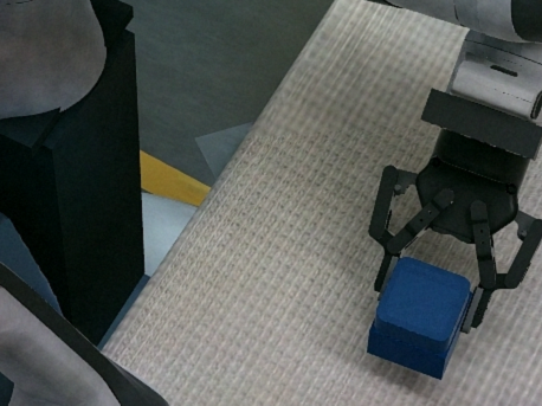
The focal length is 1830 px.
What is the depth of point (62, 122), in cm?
156.4
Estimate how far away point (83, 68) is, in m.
1.552
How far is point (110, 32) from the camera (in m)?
1.599
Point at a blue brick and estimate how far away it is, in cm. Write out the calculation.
Location: (421, 297)
Endpoints: (402, 365), (438, 267)
Apparent size = √((438 − 402)² + (365 − 267)²) = 104 px
Actual size ≈ 8.3 cm
Depth = focal length × actual size / apparent size = 1830 × 8.3 / 104 = 146.0 cm
